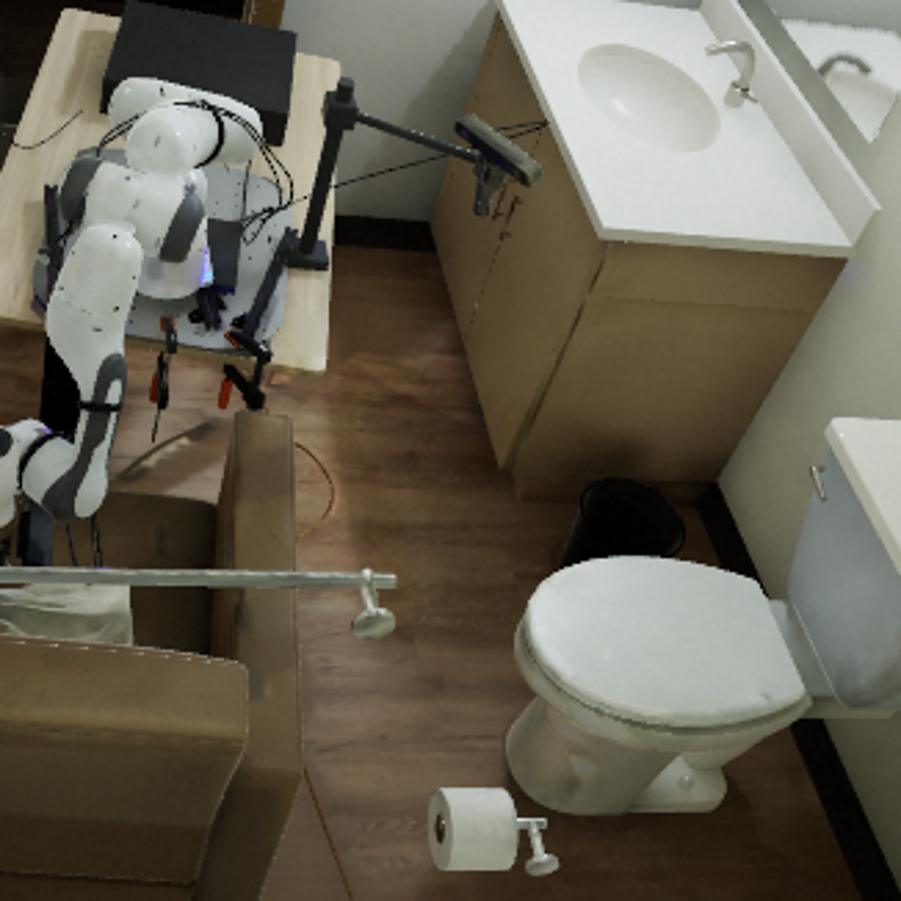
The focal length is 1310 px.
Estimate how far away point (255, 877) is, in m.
1.994
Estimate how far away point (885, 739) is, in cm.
259.1
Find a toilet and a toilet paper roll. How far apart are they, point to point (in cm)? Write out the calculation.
Toilet: at (703, 645), depth ≈ 241.9 cm
Toilet paper roll: at (462, 838), depth ≈ 196.9 cm
Difference across the image ≈ 53.5 cm
Depth difference = 241.9 - 196.9 = 45.0 cm
Distance = sqrt(difference across the image^2 + depth difference^2) = sqrt(53.5^2 + 45.0^2) = 69.9 cm
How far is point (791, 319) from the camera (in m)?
2.899
